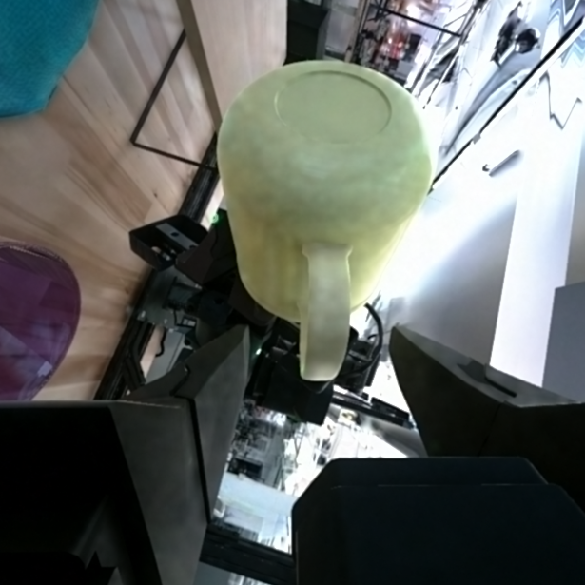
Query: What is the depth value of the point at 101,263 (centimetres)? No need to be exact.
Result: 42 cm
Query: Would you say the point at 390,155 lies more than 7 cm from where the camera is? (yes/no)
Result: yes
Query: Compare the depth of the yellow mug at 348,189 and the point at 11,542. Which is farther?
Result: the yellow mug at 348,189
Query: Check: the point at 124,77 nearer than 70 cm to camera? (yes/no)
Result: yes
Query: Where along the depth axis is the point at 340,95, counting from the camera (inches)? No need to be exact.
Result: 4 in
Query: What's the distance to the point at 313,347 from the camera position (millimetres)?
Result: 95 mm
